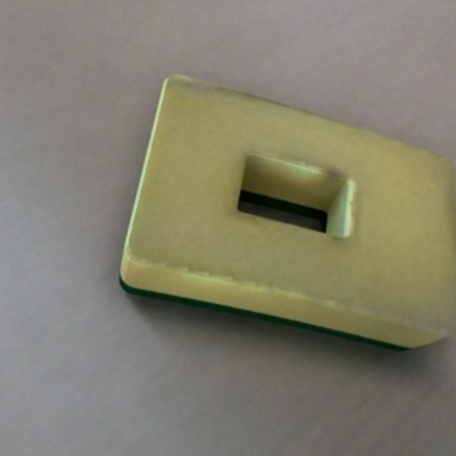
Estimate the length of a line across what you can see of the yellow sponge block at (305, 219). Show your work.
Real size ≈ 6.9 cm
Edges: (283, 324), (328, 117)
Size in pixels = √((328 − 283)² + (324 − 117)²) = 212 px
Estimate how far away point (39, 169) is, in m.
0.158
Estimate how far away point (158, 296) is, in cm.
14.5
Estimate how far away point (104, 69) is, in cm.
18.2
